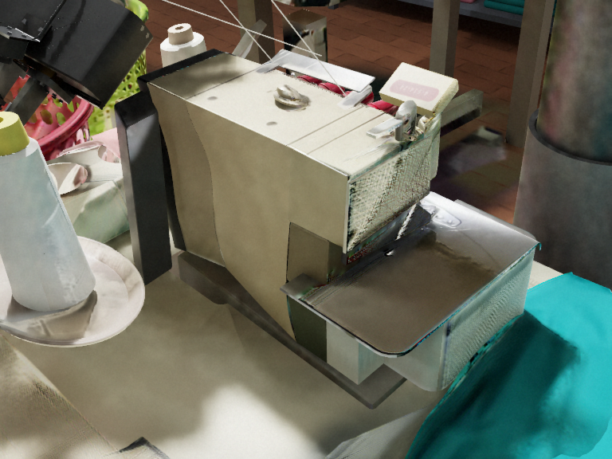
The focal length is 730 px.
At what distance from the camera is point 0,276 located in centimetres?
46.4

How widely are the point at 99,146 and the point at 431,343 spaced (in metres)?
0.486

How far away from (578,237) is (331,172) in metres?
0.486

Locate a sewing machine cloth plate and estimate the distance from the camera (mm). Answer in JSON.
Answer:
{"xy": [444, 270], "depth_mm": 604}

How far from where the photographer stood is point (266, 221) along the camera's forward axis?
617 mm

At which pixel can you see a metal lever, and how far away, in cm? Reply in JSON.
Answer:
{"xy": [385, 128], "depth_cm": 54.0}

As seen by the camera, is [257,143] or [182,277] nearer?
[257,143]

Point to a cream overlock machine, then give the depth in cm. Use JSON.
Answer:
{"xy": [297, 168], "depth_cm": 55.9}

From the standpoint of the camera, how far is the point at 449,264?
0.611m

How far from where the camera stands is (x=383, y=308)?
1.853ft

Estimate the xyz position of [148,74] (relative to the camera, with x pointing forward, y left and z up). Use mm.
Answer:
(676, 146, 144)

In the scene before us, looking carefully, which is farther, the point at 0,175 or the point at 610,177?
the point at 610,177

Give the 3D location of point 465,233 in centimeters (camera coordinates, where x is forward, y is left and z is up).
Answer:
(64.7, -14.2, -0.3)

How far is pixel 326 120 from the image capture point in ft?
1.936

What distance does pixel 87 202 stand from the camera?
790 millimetres

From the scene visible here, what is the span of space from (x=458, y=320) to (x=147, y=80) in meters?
0.350

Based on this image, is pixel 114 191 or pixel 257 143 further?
pixel 114 191

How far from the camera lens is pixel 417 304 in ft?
1.866

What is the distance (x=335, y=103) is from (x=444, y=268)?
0.165m

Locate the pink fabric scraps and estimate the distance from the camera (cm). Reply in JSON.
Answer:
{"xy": [104, 140], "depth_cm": 86.9}

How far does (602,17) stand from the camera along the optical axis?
2.486ft
